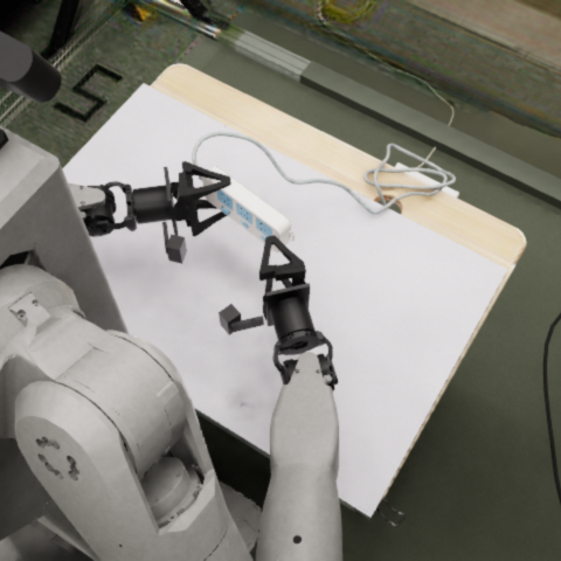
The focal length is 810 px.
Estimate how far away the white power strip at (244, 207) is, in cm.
128.5
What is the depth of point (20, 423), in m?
0.639
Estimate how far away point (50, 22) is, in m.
2.595
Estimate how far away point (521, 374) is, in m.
2.055
